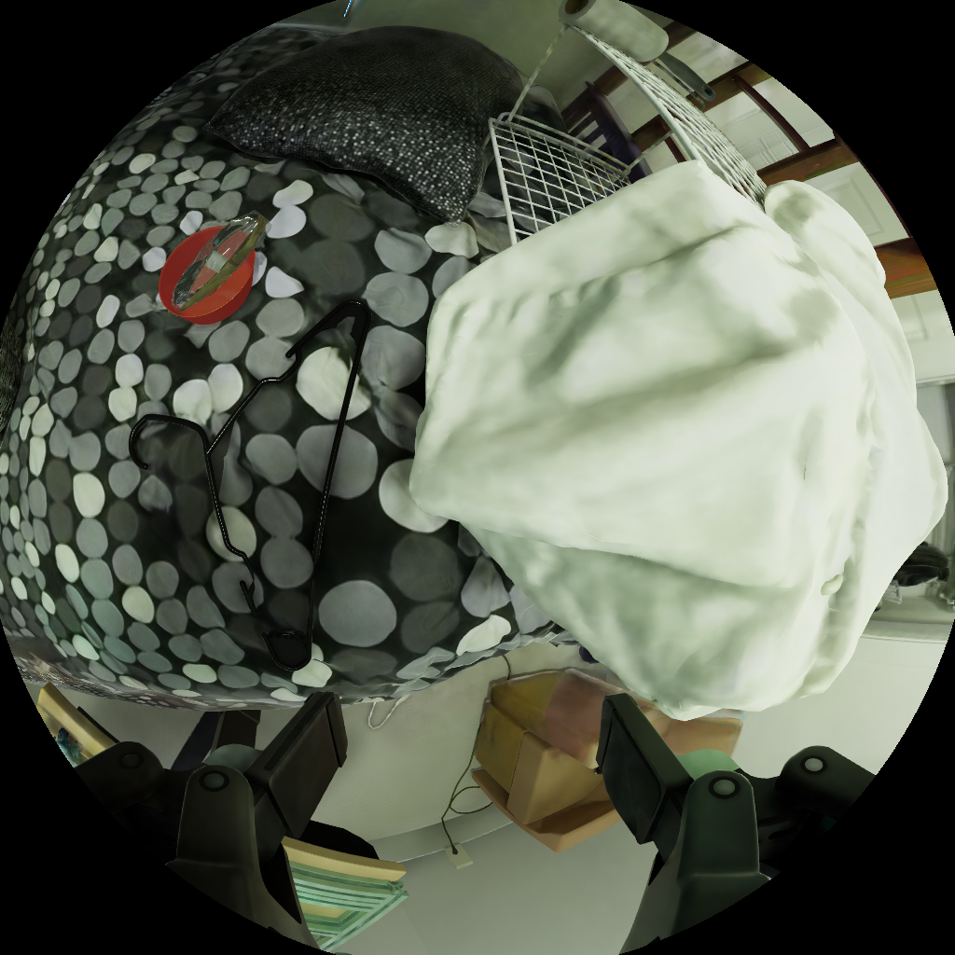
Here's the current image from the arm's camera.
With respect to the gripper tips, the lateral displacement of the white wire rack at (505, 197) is 1.2 in right.
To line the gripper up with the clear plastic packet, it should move 11.2 in left and 11.2 in up.
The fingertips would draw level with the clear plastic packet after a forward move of 5.4 in.
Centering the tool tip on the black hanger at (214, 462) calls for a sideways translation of 9.9 in left.
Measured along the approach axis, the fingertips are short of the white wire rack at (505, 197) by 6.8 in.
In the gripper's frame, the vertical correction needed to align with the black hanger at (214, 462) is 3.6 in up.
